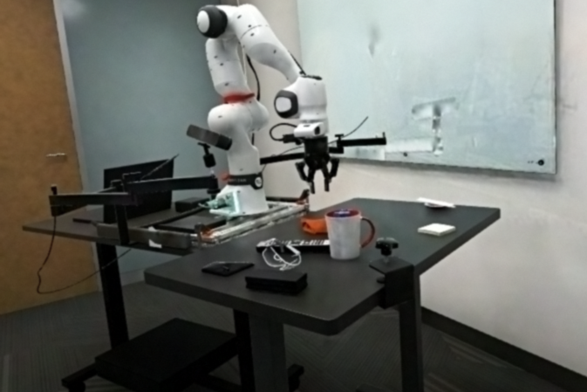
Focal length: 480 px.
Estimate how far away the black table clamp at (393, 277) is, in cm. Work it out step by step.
Physical size ≈ 14.3 cm
Endpoints: (384, 237), (400, 303)
Apparent size = sqrt((400 - 384)^2 + (303 - 237)^2) = 68 px
Distance from the camera = focal length * physical size / apparent size = 480 * 14.3 / 68 = 100.9 cm
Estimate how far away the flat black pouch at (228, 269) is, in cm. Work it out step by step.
Physical size ≈ 10.8 cm
Endpoints: (201, 269), (245, 269)
Apparent size = 245 - 201 = 44 px
Distance from the camera = focal length * physical size / apparent size = 480 * 10.8 / 44 = 117.8 cm
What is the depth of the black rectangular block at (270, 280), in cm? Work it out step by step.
Physical size ≈ 13.6 cm
Endpoints: (245, 278), (307, 283)
Apparent size = sqrt((307 - 245)^2 + (283 - 278)^2) = 62 px
Distance from the camera = focal length * physical size / apparent size = 480 * 13.6 / 62 = 105.3 cm
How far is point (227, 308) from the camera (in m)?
3.07
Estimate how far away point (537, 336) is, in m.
2.03
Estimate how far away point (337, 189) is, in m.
3.17
